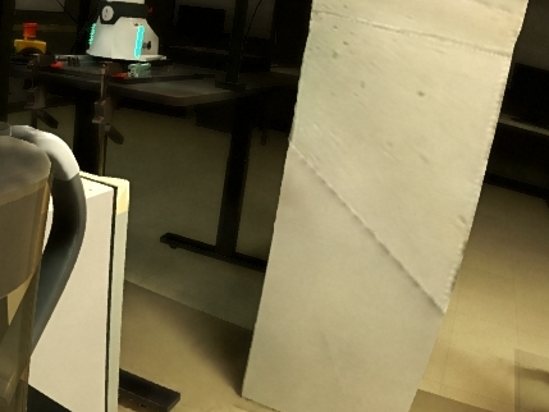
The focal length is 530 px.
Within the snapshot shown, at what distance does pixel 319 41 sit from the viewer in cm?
119.5

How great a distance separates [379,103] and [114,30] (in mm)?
645

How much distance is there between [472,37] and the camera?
41.88 inches

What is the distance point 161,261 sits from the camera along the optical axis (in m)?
2.301

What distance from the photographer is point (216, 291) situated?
2142 millimetres

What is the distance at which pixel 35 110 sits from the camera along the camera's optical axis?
113.9 cm

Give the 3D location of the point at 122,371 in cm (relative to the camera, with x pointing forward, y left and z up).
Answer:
(143.4, 42.7, -47.7)

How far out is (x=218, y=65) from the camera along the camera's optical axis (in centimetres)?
181.5

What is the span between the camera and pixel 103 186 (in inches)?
23.76

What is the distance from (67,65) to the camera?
122.8 cm

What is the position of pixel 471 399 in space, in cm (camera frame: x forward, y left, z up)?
(168.0, -68.6, -66.4)

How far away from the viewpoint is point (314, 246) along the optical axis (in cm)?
132.5

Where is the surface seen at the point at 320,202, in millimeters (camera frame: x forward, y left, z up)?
(1291, -111, 8)
